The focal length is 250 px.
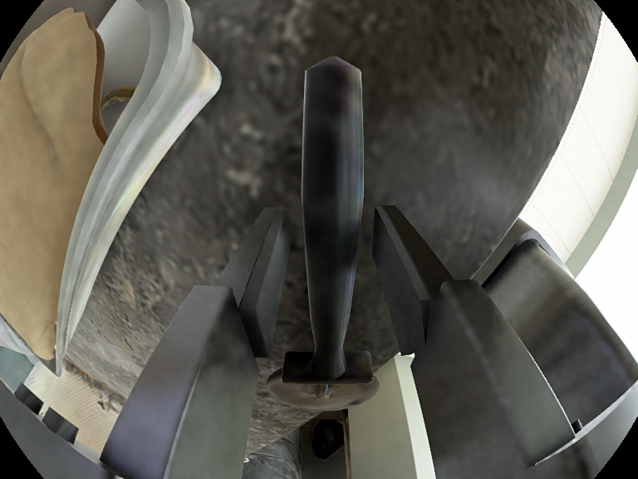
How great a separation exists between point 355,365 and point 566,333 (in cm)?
14.5

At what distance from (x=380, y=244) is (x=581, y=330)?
6.33 inches

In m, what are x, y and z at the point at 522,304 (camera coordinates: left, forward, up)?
(-0.156, 0.144, -0.050)

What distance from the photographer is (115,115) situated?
89 millimetres

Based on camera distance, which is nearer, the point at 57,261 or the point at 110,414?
the point at 57,261

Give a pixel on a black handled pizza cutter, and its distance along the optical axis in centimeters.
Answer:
(302, 381), 10.3 centimeters

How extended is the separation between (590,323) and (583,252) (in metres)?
1.720

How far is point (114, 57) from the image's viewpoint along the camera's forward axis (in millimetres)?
73

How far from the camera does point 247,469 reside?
1.101 meters

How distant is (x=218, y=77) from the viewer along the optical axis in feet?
0.257

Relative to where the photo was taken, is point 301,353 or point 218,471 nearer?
point 218,471

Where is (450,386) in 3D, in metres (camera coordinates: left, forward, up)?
(-0.019, 0.029, -0.022)

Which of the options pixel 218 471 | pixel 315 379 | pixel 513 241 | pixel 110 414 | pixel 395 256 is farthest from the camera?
pixel 110 414

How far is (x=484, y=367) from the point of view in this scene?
2.2 centimetres

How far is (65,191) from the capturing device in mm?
49

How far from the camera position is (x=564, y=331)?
101 millimetres

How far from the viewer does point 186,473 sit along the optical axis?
15 mm

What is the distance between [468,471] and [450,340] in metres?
0.020
